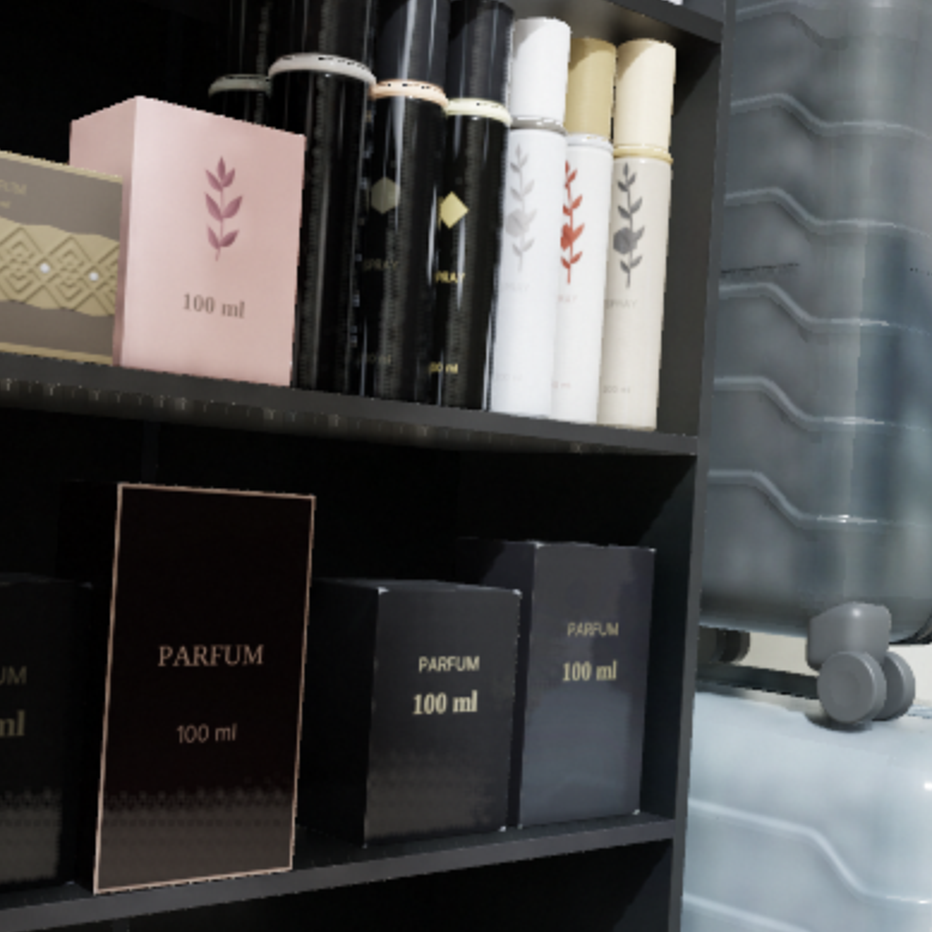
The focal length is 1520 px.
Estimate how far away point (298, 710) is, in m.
0.808
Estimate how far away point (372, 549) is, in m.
1.146
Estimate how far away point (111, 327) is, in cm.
72.9
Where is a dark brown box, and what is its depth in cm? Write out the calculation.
Position in the image: (209, 650)
Edges: (163, 886), (188, 486)
Span in pixels = sqrt((188 - 163)^2 + (886 - 486)^2) = 401 px
Actual span ≈ 20.1 cm
Distance = focal length * actual span / span in pixels = 1520 * 20.1 / 401 = 76.2 cm
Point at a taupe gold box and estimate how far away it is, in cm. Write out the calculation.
Position in the image: (49, 267)
Edges: (12, 354), (31, 201)
Span in pixels = sqrt((31 - 12)^2 + (354 - 201)^2) = 154 px
Actual span ≈ 7.1 cm
Distance = focal length * actual span / span in pixels = 1520 * 7.1 / 154 = 70.1 cm
